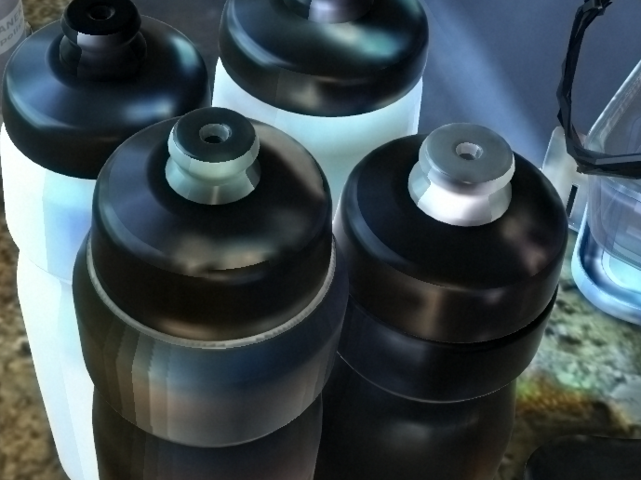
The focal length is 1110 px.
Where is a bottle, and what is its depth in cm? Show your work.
Position in the image: (190, 404)
Endpoints: (92, 381), (323, 387)
Span in the image = √((323 − 92)² + (387 − 381)²) = 231 px
Real span ≈ 6.1 cm
Distance = focal length × real span ÷ span in the image = 1110 × 6.1 ÷ 231 = 29.3 cm
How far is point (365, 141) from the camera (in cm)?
36.1
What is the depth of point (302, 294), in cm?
26.8
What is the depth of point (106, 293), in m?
0.276
